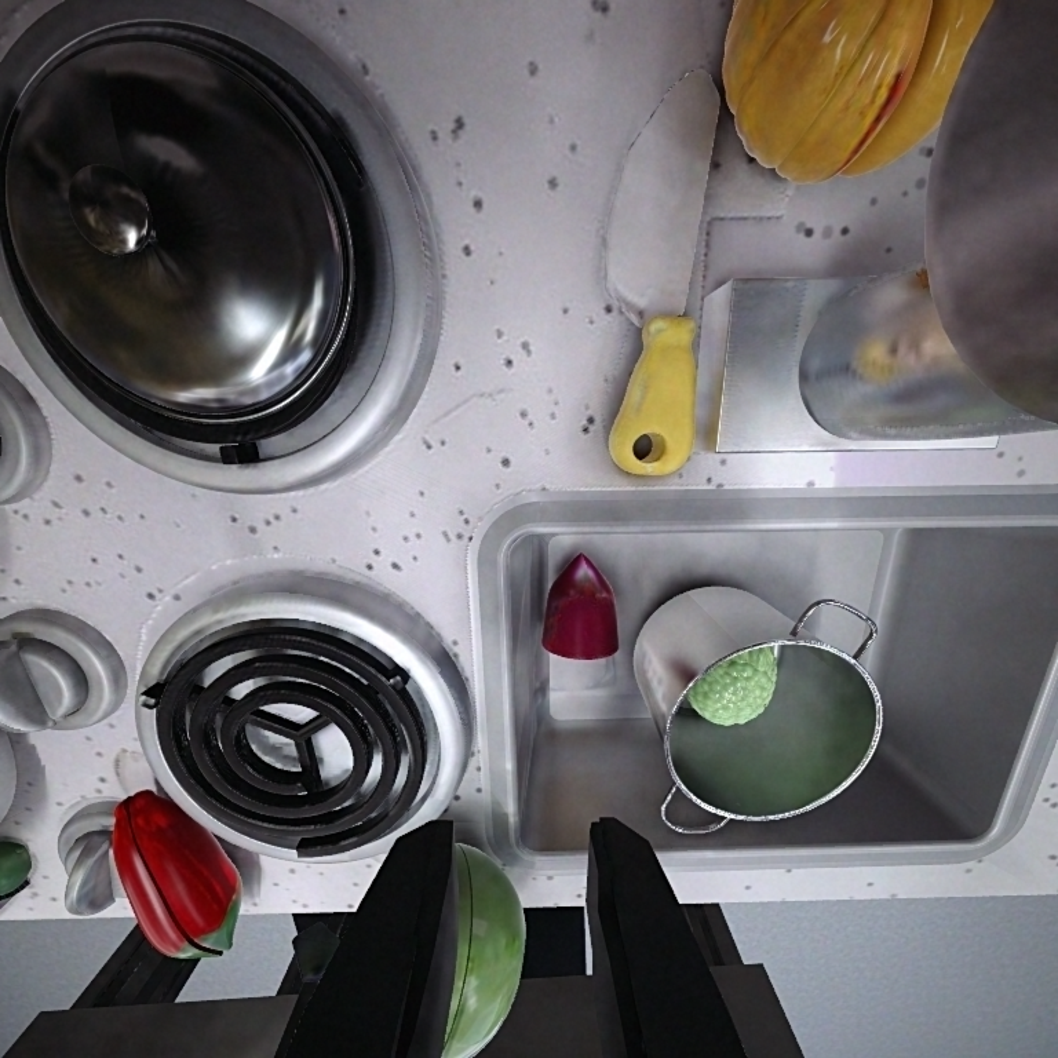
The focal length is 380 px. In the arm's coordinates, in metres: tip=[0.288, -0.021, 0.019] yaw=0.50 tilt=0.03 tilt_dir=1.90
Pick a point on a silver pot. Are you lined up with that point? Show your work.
Silver pot: pixel (799, 739)
Where the gripper would land: (525, 625)
Error right in the picture ≈ 0.140 m
Error up in the picture ≈ -0.061 m
Picture right, in the arm's axes = (cos(yaw), sin(yaw)) = (cos(0.50), sin(0.50)) = (0.878, 0.479)
Picture up, in the arm's axes = (-sin(yaw), cos(yaw)) = (-0.479, 0.878)
Move = error right × picture right + error up × picture up = 0.140 × (0.878, 0.479) + (-0.061) × (-0.479, 0.878) = (0.152, 0.014) m
Target = tip + move = (0.288, -0.021) + (0.152, 0.014) = (0.440, -0.007) m
Distance to move = √(0.152² + 0.014²) = 0.153 m
Lined up (within 0.02 m)? 0.153 ≥ 0.02, so no
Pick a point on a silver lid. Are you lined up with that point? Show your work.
Silver lid: pixel (106, 186)
Where the gripper would land: (525, 625)
Error right in the picture ≈ -0.090 m
Error up in the picture ≈ 0.146 m
Picture right, in the arm's axes = (cos(yaw), sin(yaw)) = (cos(0.50), sin(0.50)) = (0.878, 0.479)
Picture up, in the arm's axes = (-sin(yaw), cos(yaw)) = (-0.479, 0.878)
Move = error right × picture right + error up × picture up = -0.090 × (0.878, 0.479) + 0.146 × (-0.479, 0.878) = (-0.149, 0.085) m
Target = tip + move = (0.288, -0.021) + (-0.149, 0.085) = (0.139, 0.064) m
Distance to move = √((-0.149)² + 0.085²) = 0.172 m
Lined up (within 0.02 m)? 0.172 ≥ 0.02, so no
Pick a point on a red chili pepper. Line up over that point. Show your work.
Red chili pepper: pixel (161, 830)
Where the gripper would land: (525, 625)
Error right in the picture ≈ -0.149 m
Error up in the picture ≈ -0.064 m
Picture right, in the arm's axes = (cos(yaw), sin(yaw)) = (cos(0.50), sin(0.50)) = (0.878, 0.479)
Picture up, in the arm's axes = (-sin(yaw), cos(yaw)) = (-0.479, 0.878)
Move = error right × picture right + error up × picture up = -0.149 × (0.878, 0.479) + (-0.064) × (-0.479, 0.878) = (-0.100, -0.128) m
Target = tip + move = (0.288, -0.021) + (-0.100, -0.128) = (0.188, -0.149) m
Distance to move = √((-0.100)² + (-0.128)²) = 0.162 m
Lined up before the move (within 0.02 m)? 0.162 ≥ 0.02, so no
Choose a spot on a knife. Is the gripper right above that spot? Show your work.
Knife: pixel (635, 267)
Where the gripper would land: (525, 625)
Error right in the picture ≈ 0.035 m
Error up in the picture ≈ 0.143 m
Picture right, in the arm's axes = (cos(yaw), sin(yaw)) = (cos(0.50), sin(0.50)) = (0.878, 0.479)
Picture up, in the arm's axes = (-sin(yaw), cos(yaw)) = (-0.479, 0.878)
Move = error right × picture right + error up × picture up = 0.035 × (0.878, 0.479) + 0.143 × (-0.479, 0.878) = (-0.038, 0.142) m
Target = tip + move = (0.288, -0.021) + (-0.038, 0.142) = (0.250, 0.121) m
Distance to move = √((-0.038)² + 0.142²) = 0.147 m
Lined up (within 0.02 m)? 0.147 ≥ 0.02, so no
